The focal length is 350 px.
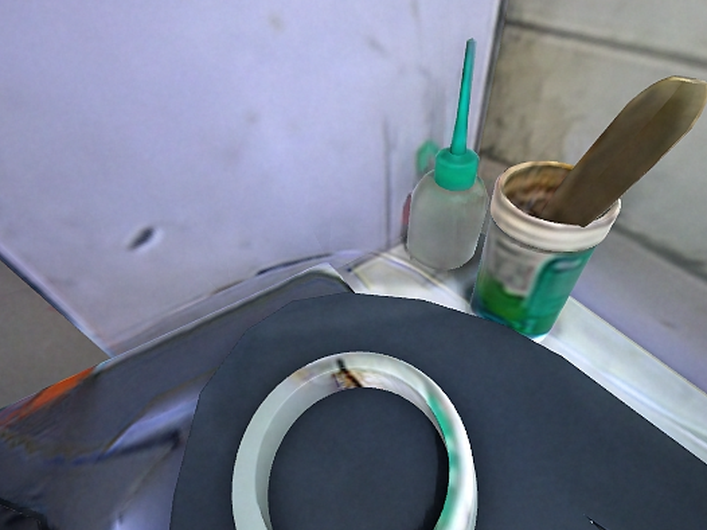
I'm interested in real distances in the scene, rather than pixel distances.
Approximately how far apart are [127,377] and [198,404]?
0.05 meters

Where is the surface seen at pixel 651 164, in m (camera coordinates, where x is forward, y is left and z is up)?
(0.094, -0.083, 0.028)

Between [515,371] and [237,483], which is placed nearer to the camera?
[237,483]

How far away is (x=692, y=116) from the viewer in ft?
0.26

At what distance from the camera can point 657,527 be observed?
0.11 m

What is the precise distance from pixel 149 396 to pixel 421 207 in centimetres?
17.0

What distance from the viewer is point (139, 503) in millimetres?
138

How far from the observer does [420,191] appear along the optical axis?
0.21 metres

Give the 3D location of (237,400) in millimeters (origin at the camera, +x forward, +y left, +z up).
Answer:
(159, 51, -60)

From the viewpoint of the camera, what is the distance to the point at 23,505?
0.14 metres

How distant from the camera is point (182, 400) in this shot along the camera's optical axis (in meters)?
0.17

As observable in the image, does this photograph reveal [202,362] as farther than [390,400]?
Yes

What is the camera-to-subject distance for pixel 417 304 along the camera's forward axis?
7.43 inches

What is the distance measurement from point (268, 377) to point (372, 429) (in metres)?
0.05

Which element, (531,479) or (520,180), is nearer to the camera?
(531,479)

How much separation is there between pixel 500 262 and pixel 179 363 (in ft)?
0.54

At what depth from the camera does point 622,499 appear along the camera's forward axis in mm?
119
